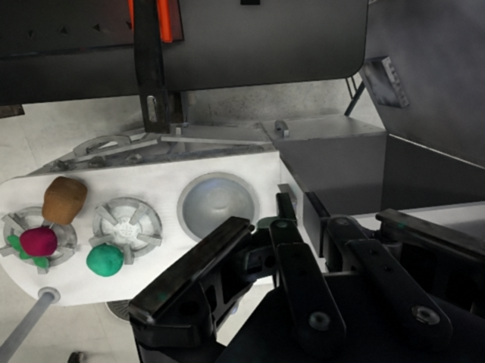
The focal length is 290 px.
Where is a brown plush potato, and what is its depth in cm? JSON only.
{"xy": [61, 197], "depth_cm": 47.7}
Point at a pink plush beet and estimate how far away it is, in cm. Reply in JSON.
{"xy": [29, 245], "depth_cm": 49.9}
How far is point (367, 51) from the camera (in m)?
0.495
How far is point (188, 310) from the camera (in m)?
0.085
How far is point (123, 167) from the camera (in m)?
0.532
